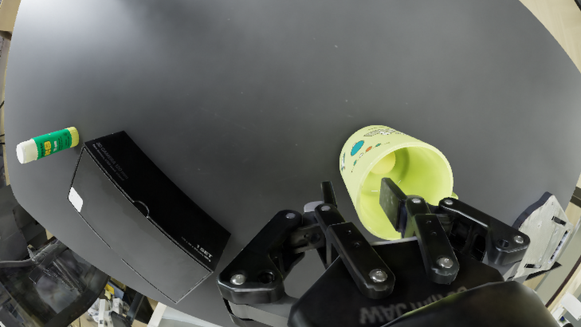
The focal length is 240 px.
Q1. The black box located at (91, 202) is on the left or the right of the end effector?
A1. left

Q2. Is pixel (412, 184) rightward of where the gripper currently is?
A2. Yes

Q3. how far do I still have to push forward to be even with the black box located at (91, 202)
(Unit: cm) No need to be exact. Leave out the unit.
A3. 2

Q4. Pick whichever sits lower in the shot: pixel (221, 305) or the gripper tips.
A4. Pixel (221, 305)

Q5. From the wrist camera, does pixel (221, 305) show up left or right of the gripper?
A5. left

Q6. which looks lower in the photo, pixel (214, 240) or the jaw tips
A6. Pixel (214, 240)

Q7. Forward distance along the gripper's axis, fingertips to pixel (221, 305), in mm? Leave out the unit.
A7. 89

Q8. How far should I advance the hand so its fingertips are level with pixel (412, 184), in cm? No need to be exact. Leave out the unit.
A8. 6

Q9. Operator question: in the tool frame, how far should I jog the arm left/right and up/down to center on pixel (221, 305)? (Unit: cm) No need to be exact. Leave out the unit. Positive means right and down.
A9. [-17, 26]

